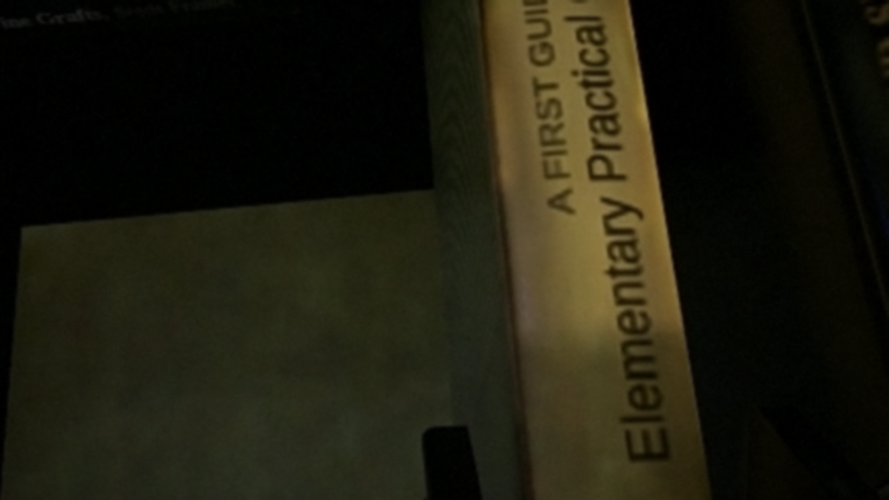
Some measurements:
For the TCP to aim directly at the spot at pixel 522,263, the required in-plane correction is 1.2 cm left and 2.9 cm up.
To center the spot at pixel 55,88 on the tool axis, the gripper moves 17.8 cm left and 2.5 cm up.
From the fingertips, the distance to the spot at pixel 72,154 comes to 41.9 cm.
